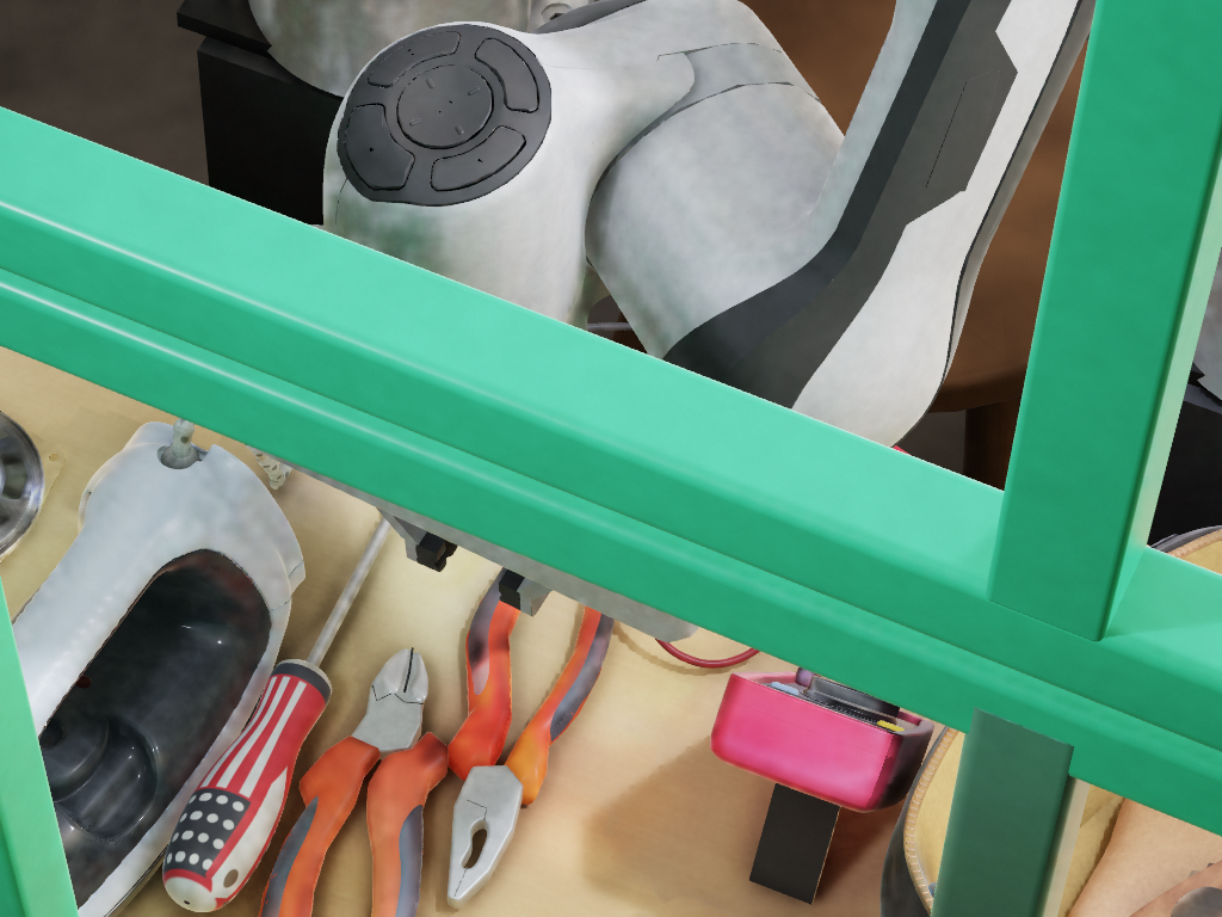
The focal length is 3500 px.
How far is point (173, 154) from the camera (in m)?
2.63
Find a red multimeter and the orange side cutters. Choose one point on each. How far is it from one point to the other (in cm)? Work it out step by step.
Red multimeter: pixel (874, 756), depth ~ 130.7 cm
Orange side cutters: pixel (400, 853), depth ~ 138.9 cm
Offset in the image plane ~ 18.7 cm
Depth offset = 138.9 - 130.7 = 8.2 cm
Total distance = sqrt(offset in the image plane**2 + depth offset**2) = sqrt(18.7**2 + 8.2**2) = 20.4 cm
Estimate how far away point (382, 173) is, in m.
1.12
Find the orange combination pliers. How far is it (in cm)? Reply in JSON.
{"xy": [483, 743], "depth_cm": 141.9}
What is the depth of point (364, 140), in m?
1.12
